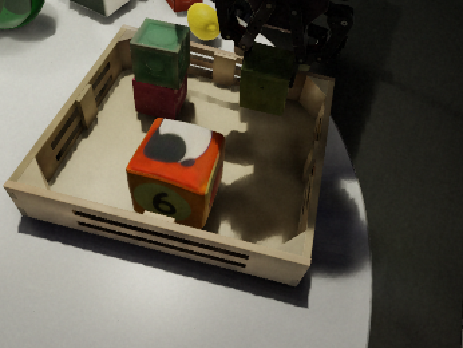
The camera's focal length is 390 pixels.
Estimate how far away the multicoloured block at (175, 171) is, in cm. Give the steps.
Actual span ≈ 9.2 cm
Endpoints: (131, 159), (220, 183)
Span in pixels = sqrt((220 - 131)^2 + (183 - 159)^2) = 92 px
Depth = focal length * actual span / span in pixels = 390 * 9.2 / 92 = 39.0 cm
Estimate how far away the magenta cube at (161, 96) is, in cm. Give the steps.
Actual span ≈ 7.0 cm
Endpoints: (133, 99), (185, 95)
Span in pixels = sqrt((185 - 133)^2 + (99 - 95)^2) = 52 px
Depth = focal length * actual span / span in pixels = 390 * 7.0 / 52 = 52.5 cm
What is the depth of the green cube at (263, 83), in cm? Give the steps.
Actual span ≈ 7.6 cm
Endpoints: (257, 111), (272, 45)
Span in pixels = sqrt((272 - 257)^2 + (111 - 45)^2) = 68 px
Depth = focal length * actual span / span in pixels = 390 * 7.6 / 68 = 43.6 cm
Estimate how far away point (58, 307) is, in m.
0.36
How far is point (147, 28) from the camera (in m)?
0.44
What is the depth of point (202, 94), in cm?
54.1
